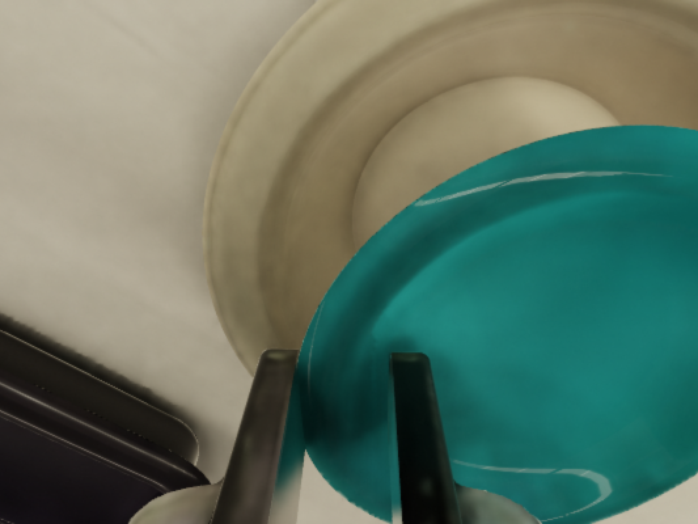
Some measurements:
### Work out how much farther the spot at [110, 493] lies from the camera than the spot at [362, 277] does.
15.5 cm

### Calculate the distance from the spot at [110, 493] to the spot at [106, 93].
18.6 cm

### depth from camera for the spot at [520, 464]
11.1 cm

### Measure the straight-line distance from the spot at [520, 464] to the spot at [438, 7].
10.0 cm

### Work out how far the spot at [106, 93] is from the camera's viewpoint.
13.4 cm

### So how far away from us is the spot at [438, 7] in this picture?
8.6 cm

